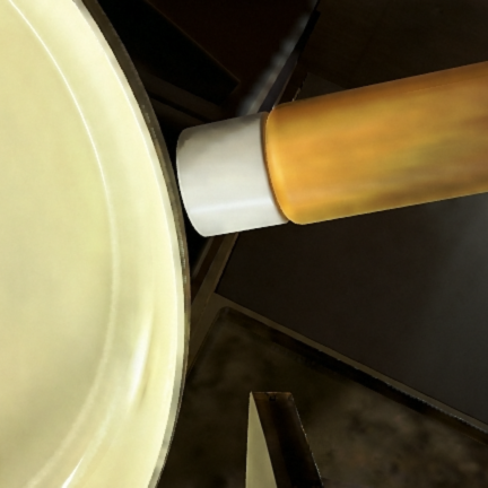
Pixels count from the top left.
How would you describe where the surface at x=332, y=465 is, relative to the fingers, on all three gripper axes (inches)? 3.3 in to the right, 4.6 in down, 6.9 in forward
